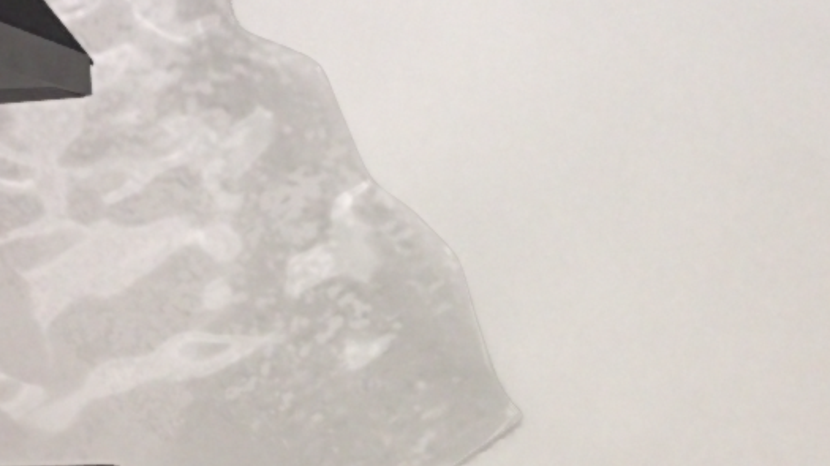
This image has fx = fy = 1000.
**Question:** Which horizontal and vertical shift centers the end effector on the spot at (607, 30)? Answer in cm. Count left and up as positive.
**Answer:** [-8.8, 9.3]

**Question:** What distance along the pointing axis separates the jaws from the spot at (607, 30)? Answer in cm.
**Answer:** 25.2

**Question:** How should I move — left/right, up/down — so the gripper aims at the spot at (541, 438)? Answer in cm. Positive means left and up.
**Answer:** [-6.6, -6.1]

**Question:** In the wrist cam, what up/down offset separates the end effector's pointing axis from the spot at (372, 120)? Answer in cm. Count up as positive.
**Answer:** 5.3

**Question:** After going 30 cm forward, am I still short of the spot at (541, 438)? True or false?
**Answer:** false

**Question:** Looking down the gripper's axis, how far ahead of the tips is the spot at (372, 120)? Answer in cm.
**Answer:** 21.0

